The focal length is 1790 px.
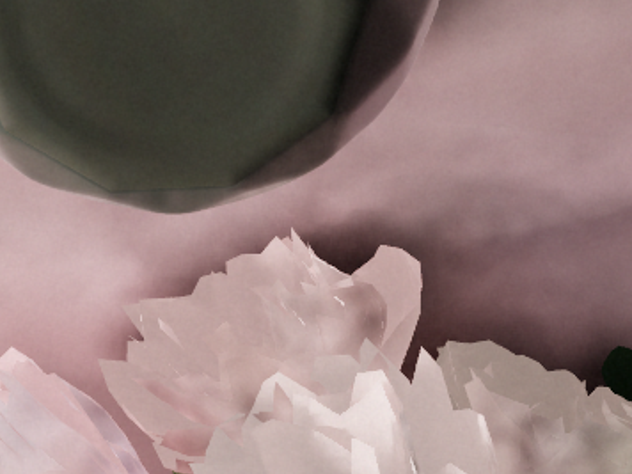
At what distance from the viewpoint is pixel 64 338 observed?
1.002 ft

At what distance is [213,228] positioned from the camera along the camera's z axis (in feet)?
0.974

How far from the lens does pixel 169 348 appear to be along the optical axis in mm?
284

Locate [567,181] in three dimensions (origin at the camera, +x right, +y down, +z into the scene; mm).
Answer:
(41, -9, 296)

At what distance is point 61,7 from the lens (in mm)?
203

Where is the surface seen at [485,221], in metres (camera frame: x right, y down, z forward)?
(0.027, -0.003, 0.296)

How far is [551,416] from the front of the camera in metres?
0.295

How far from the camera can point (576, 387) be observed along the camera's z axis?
0.969ft

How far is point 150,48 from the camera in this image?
0.206m

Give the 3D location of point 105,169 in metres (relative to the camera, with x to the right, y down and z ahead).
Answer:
(-0.025, -0.008, 0.212)

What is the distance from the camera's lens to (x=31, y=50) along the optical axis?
0.672 ft

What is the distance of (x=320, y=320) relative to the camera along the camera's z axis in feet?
0.875
